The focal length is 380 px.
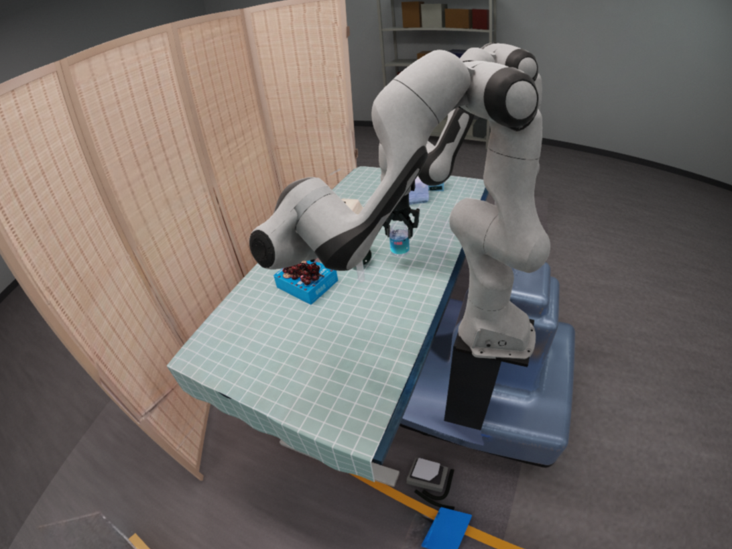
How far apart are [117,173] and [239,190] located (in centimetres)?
69.5

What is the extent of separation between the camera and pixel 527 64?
0.853m

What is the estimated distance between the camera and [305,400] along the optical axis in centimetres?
92.1

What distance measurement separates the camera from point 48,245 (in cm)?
80.8

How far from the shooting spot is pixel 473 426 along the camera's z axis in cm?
124.1

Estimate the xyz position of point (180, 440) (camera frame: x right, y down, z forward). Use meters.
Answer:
(-0.797, 0.697, 1.383)

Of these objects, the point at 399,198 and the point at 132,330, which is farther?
the point at 132,330

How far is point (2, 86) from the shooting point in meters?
0.573

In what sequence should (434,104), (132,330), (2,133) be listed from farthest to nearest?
1. (132,330)
2. (2,133)
3. (434,104)

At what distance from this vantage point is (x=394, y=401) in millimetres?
895

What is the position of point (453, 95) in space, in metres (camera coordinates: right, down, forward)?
(0.141, -0.294, 0.565)

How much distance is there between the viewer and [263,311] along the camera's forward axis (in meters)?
1.192

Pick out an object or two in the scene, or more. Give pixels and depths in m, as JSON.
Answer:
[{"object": "blue folder", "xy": [444, 522], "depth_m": 1.239}]

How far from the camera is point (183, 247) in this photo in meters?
1.505

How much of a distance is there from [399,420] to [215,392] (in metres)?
0.516

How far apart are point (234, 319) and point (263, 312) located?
0.325 feet

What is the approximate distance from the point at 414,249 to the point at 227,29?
4.276 feet
